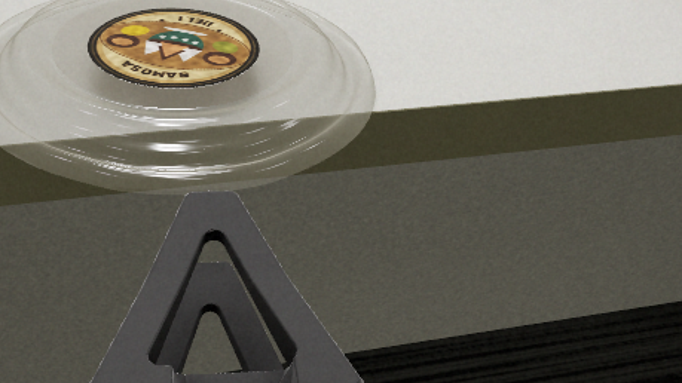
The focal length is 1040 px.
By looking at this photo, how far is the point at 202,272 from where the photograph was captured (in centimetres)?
32.5

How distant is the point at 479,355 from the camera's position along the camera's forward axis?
136.2 centimetres

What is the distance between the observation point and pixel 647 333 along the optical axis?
143.0 cm

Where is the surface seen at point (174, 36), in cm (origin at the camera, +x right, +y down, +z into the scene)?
(-6.4, -5.9, 39.6)

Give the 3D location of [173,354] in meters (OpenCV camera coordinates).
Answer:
(-0.051, 0.049, 0.310)

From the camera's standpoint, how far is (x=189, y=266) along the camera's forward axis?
0.272m

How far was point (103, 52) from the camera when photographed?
0.381 meters

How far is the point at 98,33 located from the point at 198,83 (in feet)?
0.174

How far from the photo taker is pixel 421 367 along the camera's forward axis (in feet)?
4.374

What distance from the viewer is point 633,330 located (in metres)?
1.432

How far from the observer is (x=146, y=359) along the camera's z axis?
0.803 feet

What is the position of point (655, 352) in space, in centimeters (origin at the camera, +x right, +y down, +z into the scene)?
(42.0, 21.5, 139.9)

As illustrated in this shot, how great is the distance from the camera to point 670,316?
4.800ft

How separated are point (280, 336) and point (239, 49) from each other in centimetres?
15.9
